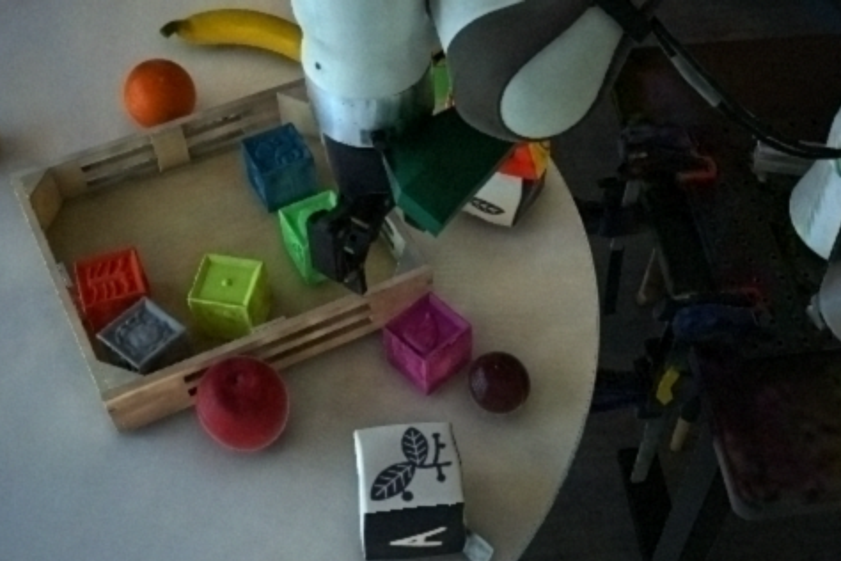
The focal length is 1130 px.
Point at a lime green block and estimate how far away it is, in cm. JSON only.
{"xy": [220, 306], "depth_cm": 98.3}
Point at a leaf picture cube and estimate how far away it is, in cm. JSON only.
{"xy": [423, 467], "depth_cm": 86.7}
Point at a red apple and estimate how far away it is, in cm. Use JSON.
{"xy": [252, 414], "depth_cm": 91.0}
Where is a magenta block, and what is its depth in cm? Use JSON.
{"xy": [440, 341], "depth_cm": 97.2}
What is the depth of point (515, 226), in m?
1.117
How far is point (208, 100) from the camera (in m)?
1.196
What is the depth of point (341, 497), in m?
0.941
